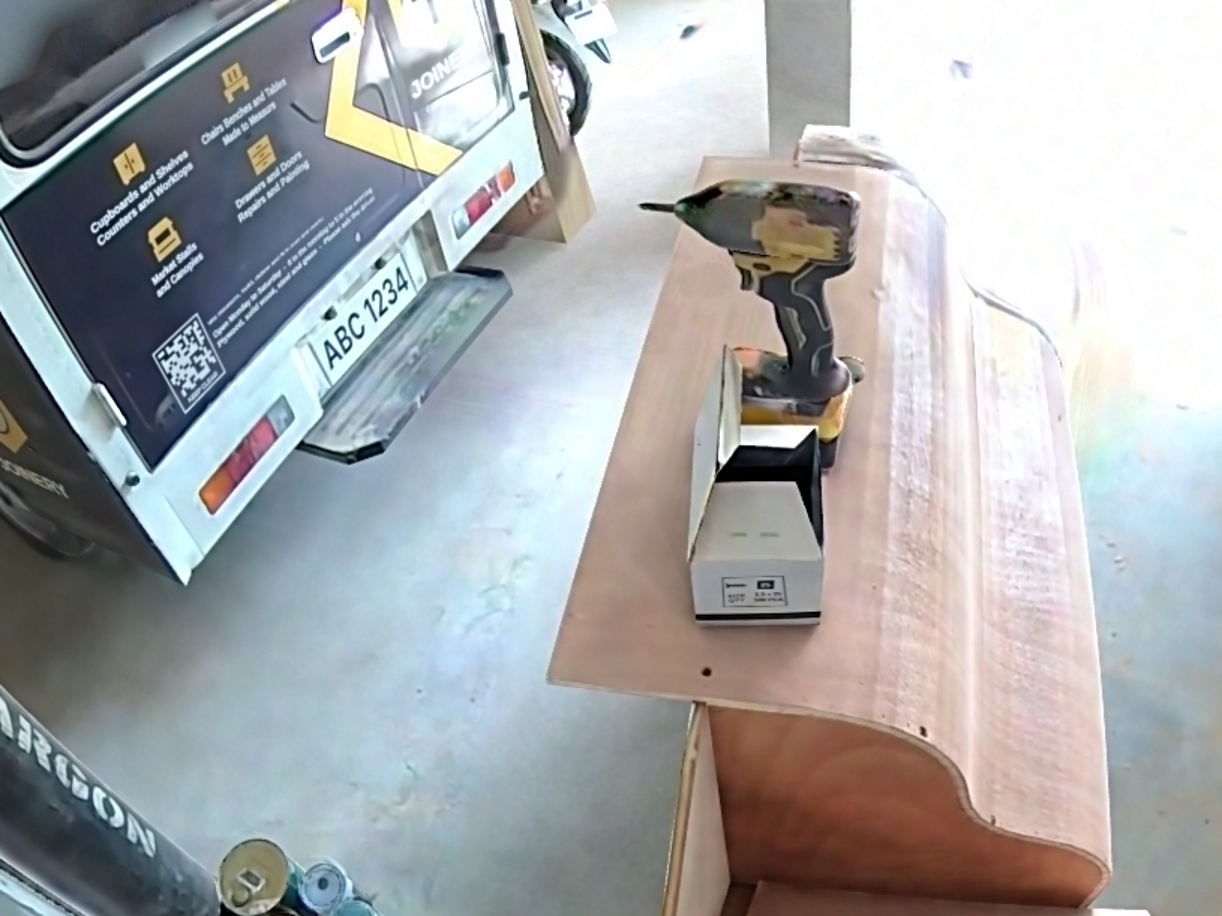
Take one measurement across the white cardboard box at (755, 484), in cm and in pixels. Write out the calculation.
Actual size ≈ 9.8 cm
Opposite edges: (691, 484), (821, 484)
Size in the image = 821 - 691 = 130 px
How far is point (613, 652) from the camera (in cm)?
68.8
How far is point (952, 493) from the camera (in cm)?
84.3
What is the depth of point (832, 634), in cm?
68.8
